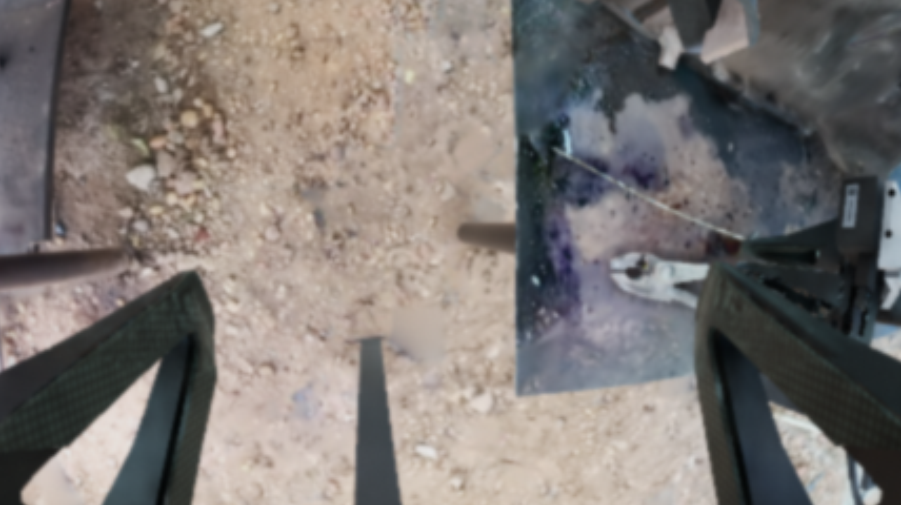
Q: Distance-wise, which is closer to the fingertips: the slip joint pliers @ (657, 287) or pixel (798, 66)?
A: the slip joint pliers @ (657, 287)
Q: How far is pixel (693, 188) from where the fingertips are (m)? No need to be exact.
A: approx. 0.38 m
